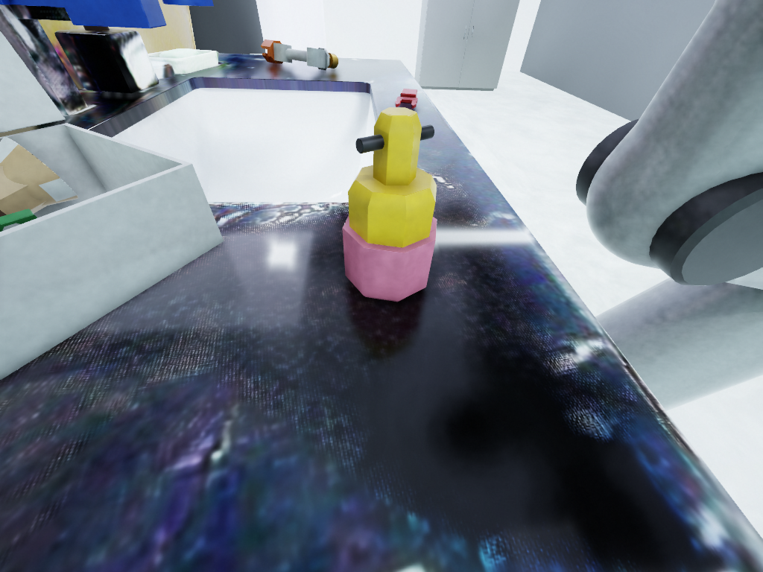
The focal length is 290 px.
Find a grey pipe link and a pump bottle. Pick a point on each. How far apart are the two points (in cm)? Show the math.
Grey pipe link: pixel (278, 50), depth ≈ 58.9 cm
Pump bottle: pixel (87, 48), depth ≈ 37.1 cm
Gap in the image plane ≈ 23.8 cm
Depth gap = 58.9 − 37.1 = 21.8 cm
Distance = √(gap in the image plane² + depth gap²) = √(23.8² + 21.8²) = 32.3 cm
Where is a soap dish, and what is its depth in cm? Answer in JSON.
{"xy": [211, 59], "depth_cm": 56.2}
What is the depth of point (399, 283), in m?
0.133
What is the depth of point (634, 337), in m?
0.447
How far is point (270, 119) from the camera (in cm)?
54.5
